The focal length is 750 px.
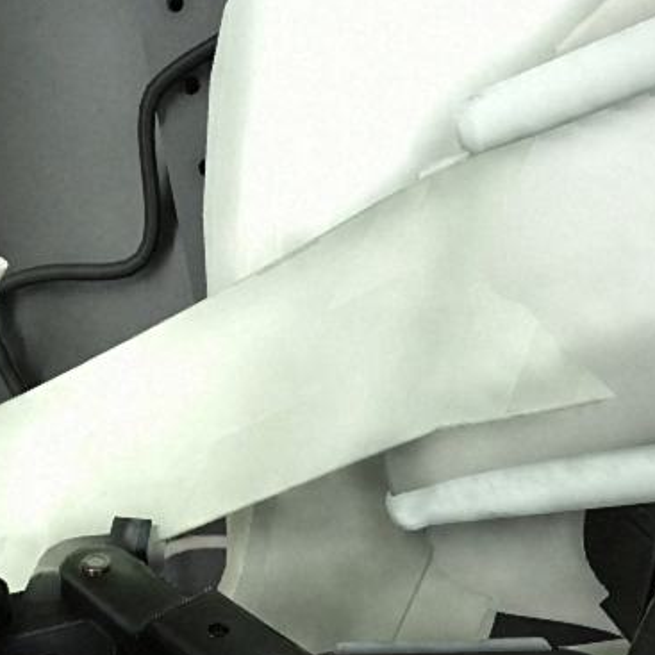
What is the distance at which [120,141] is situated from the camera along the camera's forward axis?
0.833ft

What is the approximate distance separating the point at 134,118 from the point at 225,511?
0.553 ft

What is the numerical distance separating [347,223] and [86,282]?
0.497 ft

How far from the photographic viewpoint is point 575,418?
0.128m

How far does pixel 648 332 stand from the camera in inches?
4.84

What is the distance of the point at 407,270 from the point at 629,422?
4.3 centimetres

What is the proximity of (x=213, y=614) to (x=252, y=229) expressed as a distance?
70 mm

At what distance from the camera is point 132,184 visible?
0.831ft

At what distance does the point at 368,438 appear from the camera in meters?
0.128

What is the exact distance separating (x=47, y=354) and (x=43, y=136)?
7.4 cm

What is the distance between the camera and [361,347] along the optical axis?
128mm

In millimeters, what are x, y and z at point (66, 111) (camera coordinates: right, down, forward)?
(-89, -73, 255)

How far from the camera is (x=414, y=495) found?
13.5 centimetres

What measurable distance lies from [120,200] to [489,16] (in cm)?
15.4

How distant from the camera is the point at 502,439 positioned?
5.17 inches

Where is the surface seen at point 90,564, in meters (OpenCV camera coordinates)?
(-0.036, 0.036, 0.106)

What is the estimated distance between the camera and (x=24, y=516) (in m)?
0.129

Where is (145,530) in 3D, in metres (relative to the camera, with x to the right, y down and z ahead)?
(-0.031, 0.035, 0.123)
